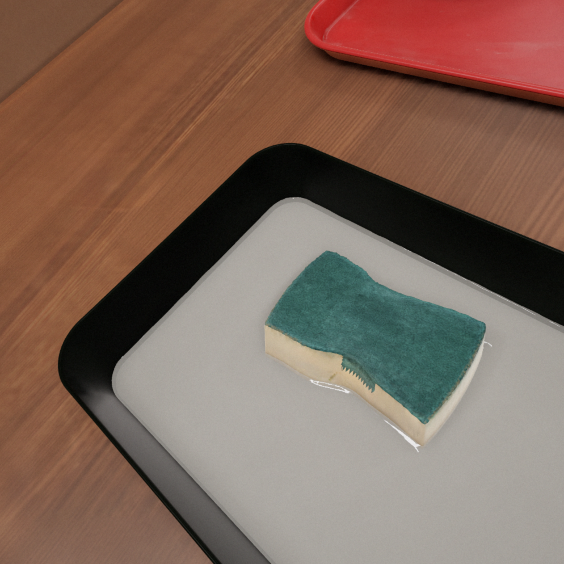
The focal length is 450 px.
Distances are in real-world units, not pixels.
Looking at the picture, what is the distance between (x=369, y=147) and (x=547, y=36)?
148mm

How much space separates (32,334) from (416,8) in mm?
390

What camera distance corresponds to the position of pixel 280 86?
1.234 ft

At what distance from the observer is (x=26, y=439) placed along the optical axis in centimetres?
24.4

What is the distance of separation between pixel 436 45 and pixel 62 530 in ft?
1.33

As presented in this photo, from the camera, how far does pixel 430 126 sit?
0.32m

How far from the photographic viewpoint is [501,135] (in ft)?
0.98

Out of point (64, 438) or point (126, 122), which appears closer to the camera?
point (64, 438)

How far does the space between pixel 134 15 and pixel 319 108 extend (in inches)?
11.72

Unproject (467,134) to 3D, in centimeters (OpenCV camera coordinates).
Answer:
(11.9, -9.4, 30.4)

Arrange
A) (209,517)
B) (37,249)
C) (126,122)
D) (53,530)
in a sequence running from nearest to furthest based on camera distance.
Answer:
(209,517) < (53,530) < (37,249) < (126,122)

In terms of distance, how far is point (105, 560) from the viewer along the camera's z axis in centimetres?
20.1

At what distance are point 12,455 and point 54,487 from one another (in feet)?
0.12

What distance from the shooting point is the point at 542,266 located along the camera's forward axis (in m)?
0.20

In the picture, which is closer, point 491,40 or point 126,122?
point 491,40

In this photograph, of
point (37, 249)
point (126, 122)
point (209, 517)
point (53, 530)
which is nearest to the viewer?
point (209, 517)

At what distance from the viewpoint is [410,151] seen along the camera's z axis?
0.31 metres

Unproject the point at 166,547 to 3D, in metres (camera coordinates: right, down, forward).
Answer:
(-0.054, 0.125, 0.199)

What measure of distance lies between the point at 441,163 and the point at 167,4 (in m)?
0.38

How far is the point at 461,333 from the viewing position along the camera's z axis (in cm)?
19.8

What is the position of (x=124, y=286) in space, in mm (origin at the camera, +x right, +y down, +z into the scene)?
(-86, 3, 238)

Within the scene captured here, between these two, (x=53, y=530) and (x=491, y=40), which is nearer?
(x=53, y=530)

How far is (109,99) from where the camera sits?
42.4 centimetres
